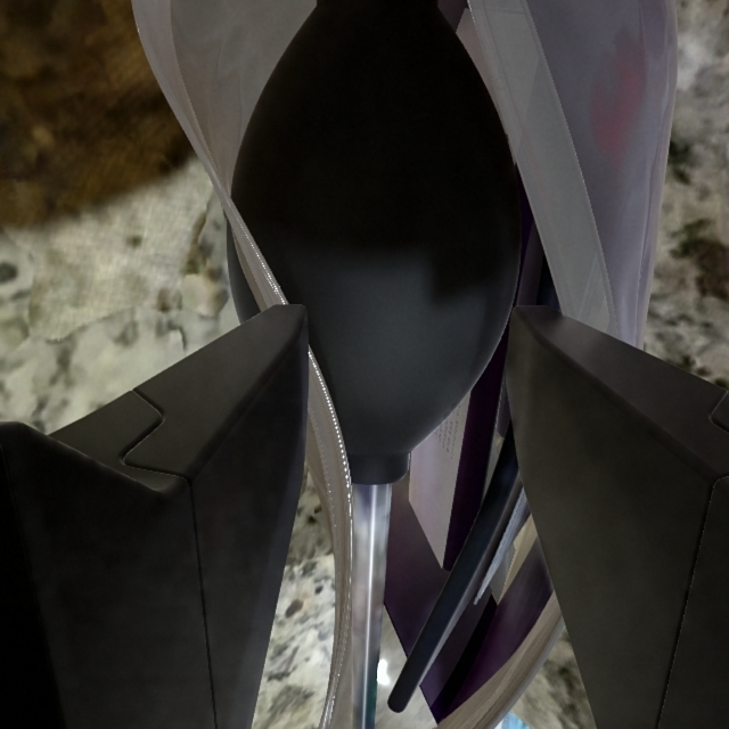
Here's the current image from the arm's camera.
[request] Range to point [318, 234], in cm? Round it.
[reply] 14 cm
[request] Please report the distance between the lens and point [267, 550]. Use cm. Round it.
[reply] 8 cm
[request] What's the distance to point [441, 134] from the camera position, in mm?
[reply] 139 mm
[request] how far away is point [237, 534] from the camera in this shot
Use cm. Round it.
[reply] 7 cm
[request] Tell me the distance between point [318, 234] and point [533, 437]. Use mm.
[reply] 58 mm
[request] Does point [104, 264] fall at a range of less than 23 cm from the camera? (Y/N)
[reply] Y
